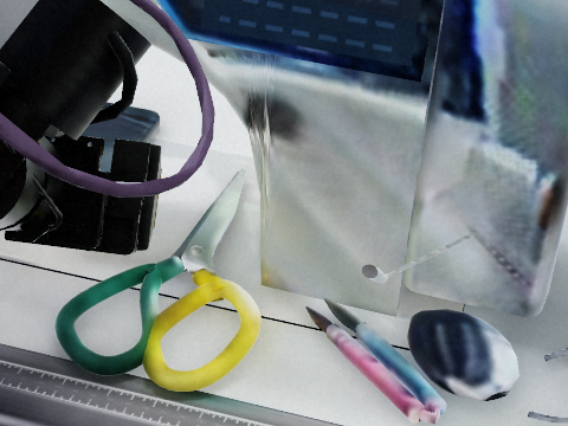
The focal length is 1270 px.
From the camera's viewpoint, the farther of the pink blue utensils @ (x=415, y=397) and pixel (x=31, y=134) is the pink blue utensils @ (x=415, y=397).
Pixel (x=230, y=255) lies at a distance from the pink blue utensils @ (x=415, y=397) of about 171 mm.
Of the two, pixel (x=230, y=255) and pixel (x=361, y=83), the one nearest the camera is pixel (x=361, y=83).
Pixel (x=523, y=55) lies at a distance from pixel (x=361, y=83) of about 88 mm.
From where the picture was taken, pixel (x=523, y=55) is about 660 mm away.
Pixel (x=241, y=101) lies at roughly 716 mm from the camera.
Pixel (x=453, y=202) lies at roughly 714 mm from the camera.
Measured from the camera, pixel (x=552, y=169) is 688 mm away.
